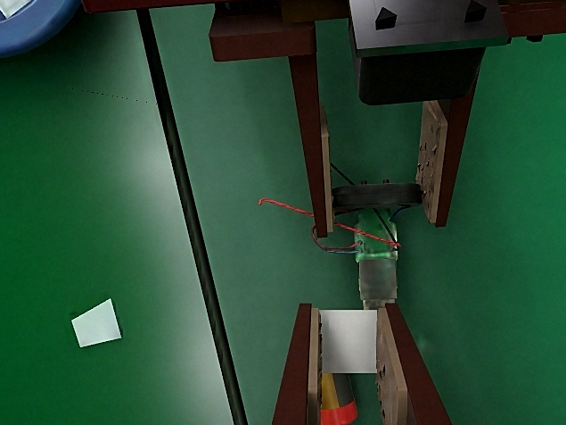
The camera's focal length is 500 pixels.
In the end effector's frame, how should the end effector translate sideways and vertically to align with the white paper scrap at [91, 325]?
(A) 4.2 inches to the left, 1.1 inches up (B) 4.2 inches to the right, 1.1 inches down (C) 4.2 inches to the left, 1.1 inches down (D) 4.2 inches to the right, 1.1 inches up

C

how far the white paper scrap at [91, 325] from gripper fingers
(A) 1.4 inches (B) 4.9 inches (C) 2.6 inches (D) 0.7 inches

B

